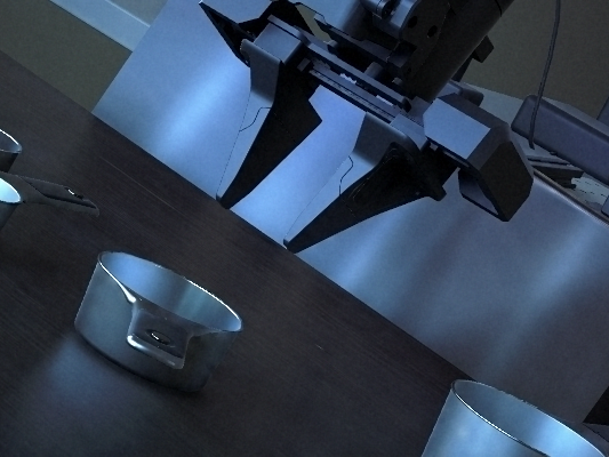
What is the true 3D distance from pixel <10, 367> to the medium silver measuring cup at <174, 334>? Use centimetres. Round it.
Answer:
7
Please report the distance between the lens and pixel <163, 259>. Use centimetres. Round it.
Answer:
127
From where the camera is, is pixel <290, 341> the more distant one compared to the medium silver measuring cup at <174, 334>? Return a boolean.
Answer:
true
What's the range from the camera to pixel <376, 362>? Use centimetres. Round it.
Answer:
129
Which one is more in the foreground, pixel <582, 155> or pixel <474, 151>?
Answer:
pixel <474, 151>
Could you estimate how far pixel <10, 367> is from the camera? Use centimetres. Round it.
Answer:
96
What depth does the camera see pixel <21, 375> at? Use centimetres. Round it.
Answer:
96
